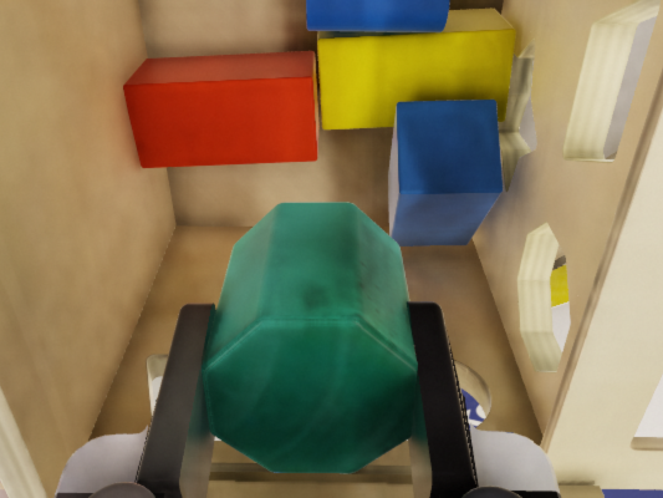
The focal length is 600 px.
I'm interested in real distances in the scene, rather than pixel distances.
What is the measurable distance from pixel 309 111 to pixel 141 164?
5.9 cm

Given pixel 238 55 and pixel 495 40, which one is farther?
pixel 238 55

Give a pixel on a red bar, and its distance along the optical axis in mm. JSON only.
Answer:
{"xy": [166, 101], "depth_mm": 186}

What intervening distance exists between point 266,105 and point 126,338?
8.4 centimetres

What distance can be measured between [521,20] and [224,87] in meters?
0.091

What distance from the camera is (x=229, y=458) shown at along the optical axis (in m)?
0.153

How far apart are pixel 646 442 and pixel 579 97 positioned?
0.274 ft

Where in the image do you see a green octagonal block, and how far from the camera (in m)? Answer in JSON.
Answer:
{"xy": [309, 385], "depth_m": 0.103}

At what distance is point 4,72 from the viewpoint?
116 mm

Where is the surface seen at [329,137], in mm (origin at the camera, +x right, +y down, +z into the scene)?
(-1, -42, 224)

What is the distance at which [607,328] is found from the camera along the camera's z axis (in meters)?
0.122

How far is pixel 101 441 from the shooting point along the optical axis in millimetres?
93

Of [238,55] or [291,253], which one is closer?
[291,253]

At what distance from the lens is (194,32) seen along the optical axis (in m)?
0.203

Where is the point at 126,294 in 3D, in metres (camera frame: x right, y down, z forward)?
(-0.064, 0.014, 0.186)

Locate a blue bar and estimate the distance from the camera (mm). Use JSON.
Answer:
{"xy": [462, 133], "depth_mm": 174}

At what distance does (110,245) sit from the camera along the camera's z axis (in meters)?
0.173

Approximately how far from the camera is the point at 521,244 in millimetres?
179

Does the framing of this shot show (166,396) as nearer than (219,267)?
Yes

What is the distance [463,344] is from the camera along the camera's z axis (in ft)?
0.622
